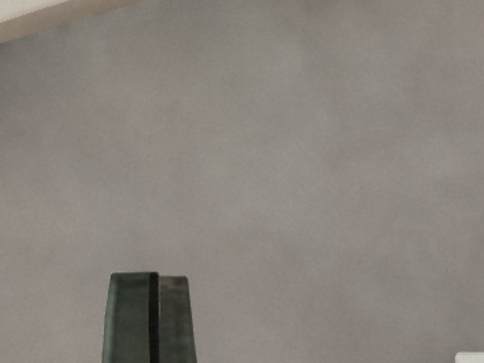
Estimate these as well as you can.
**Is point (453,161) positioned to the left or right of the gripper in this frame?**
The answer is right.

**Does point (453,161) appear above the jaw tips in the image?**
Yes.

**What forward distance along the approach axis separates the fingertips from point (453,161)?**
5.2 centimeters along the approach axis.

